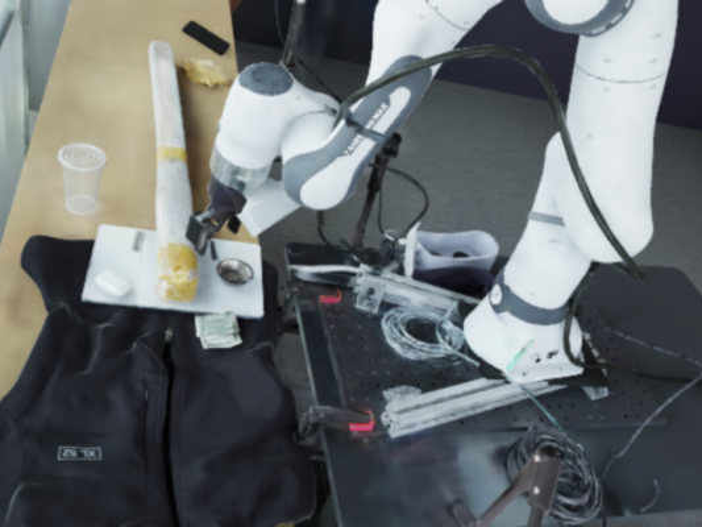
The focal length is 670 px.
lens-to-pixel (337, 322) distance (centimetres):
116.1
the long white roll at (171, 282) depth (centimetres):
109.1
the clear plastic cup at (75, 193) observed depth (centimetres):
121.8
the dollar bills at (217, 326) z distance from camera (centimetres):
111.0
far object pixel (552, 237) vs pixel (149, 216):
pixel (149, 216)
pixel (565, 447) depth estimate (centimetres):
107.5
